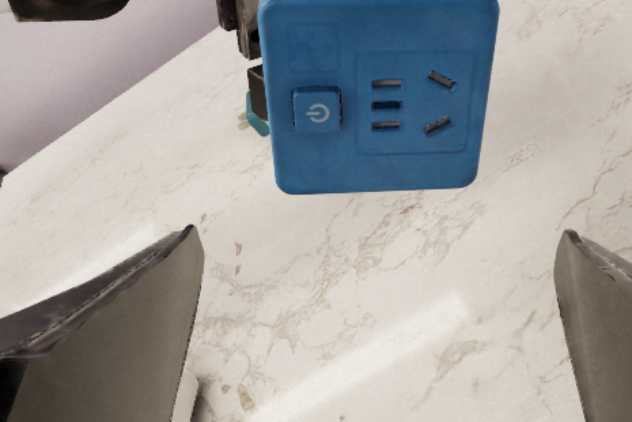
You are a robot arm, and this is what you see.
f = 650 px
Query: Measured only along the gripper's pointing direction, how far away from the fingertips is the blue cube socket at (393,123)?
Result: 4.2 cm
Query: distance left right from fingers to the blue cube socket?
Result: Right 0.5 cm
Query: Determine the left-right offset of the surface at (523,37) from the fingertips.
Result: Right 10.4 cm
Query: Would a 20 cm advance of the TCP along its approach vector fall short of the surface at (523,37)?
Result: Yes
